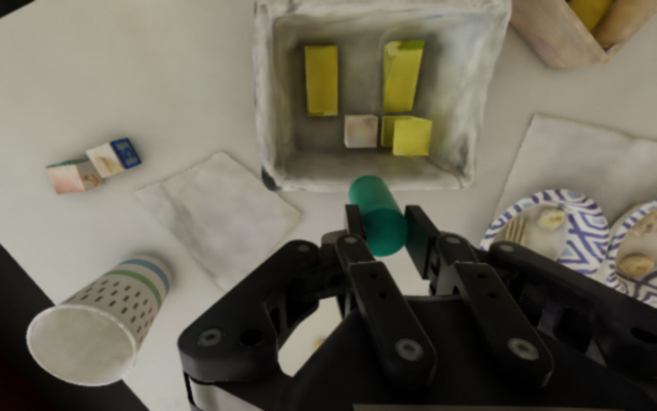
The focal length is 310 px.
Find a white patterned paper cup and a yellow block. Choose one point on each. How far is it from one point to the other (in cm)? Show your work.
White patterned paper cup: pixel (73, 339), depth ≈ 29.8 cm
Yellow block: pixel (327, 59), depth ≈ 28.1 cm
Difference in the image plane ≈ 35.9 cm
Depth difference = 29.8 − 28.1 = 1.7 cm
Distance = √(difference in the image plane² + depth difference²) = √(35.9² + 1.7²) = 35.9 cm
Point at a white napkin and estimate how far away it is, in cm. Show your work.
Pixel: (235, 227)
Opposite edges: (186, 170), (266, 256)
Size in the image = √((266 − 186)² + (256 − 170)²) = 117 px
Physical size ≈ 13.1 cm
Depth = focal length × physical size / size in the image = 310 × 13.1 / 117 = 34.7 cm
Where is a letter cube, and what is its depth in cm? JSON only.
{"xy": [107, 154], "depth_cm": 29.4}
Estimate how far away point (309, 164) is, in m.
0.28
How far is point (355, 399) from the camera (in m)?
0.06
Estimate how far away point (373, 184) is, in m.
0.19
